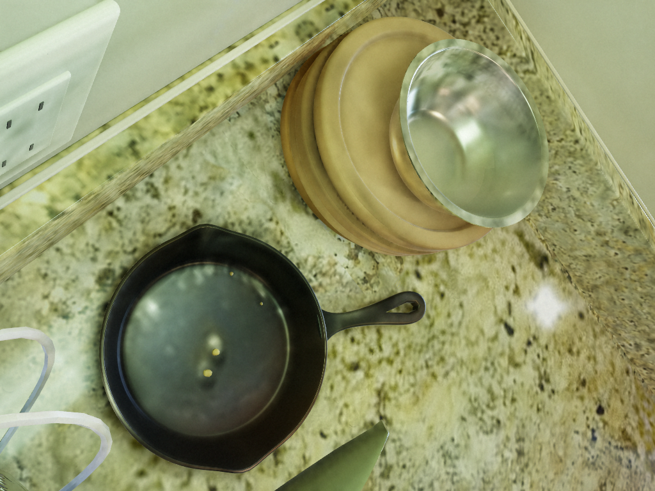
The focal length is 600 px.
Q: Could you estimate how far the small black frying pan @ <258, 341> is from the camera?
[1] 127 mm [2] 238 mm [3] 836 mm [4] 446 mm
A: 4
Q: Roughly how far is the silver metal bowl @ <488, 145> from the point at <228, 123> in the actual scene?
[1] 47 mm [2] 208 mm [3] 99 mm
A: 2
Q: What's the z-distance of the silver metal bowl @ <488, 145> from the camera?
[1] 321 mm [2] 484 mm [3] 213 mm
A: 2
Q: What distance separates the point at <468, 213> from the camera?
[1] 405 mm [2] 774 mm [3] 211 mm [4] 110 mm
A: 1
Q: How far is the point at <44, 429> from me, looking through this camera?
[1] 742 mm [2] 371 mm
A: 2
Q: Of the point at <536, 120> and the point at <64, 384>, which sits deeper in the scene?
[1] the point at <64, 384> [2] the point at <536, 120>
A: 2
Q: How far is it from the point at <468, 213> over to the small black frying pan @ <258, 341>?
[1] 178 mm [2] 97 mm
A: 1
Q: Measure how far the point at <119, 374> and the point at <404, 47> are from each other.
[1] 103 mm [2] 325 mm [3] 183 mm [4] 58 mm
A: 2
